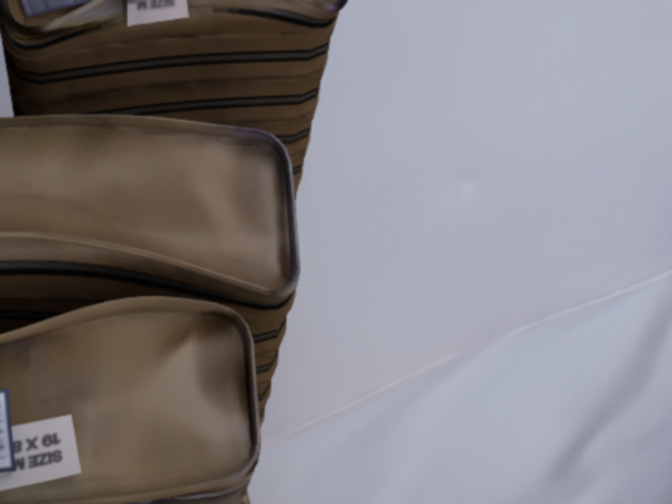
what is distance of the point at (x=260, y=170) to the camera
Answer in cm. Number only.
64.6
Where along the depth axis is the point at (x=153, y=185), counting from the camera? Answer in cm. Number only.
64.5
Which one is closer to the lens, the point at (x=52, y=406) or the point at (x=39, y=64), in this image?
point at (x=52, y=406)
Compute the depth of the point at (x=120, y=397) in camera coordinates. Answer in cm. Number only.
59.7
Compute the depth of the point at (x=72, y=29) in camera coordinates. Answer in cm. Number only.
70.9
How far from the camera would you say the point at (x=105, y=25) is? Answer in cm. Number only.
71.6
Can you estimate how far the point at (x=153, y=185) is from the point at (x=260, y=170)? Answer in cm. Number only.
5.1
